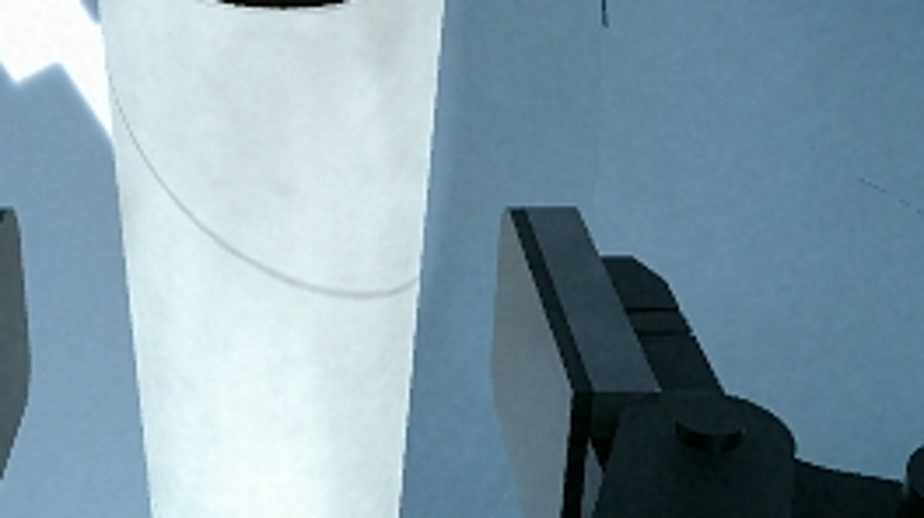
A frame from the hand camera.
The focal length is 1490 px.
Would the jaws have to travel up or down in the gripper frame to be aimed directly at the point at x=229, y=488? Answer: down
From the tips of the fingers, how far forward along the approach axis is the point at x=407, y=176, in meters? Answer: 0.030 m
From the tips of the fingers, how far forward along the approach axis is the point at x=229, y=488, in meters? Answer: 0.040 m
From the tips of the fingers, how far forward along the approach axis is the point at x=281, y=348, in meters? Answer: 0.029 m
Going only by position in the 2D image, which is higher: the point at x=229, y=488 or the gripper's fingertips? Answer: the gripper's fingertips
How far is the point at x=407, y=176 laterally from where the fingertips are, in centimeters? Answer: right 1.6 cm
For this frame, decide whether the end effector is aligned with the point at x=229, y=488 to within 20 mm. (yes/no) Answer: no
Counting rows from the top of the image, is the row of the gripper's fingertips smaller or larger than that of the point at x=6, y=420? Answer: smaller
